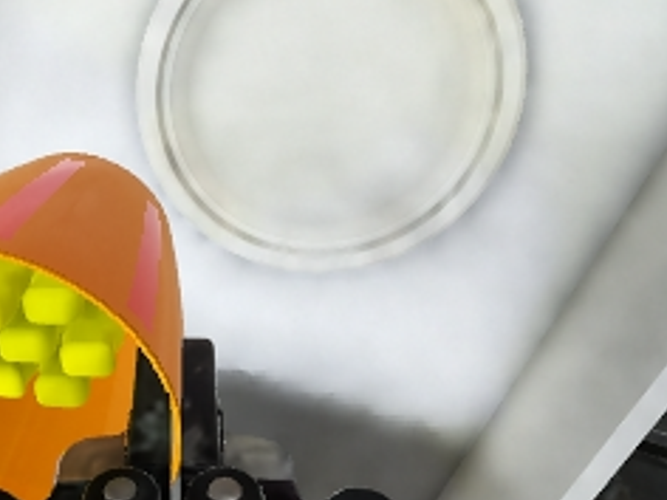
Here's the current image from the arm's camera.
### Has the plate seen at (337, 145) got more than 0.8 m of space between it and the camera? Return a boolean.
False

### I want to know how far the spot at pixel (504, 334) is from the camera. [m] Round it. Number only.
0.44

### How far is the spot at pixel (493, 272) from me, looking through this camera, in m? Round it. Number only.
0.42

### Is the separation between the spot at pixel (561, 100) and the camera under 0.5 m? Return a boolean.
True

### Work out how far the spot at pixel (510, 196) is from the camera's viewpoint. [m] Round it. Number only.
0.40

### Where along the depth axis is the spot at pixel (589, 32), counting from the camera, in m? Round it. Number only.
0.37

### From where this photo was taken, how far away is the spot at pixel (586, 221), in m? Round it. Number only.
0.41

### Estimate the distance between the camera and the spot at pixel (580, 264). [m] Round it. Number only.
0.42

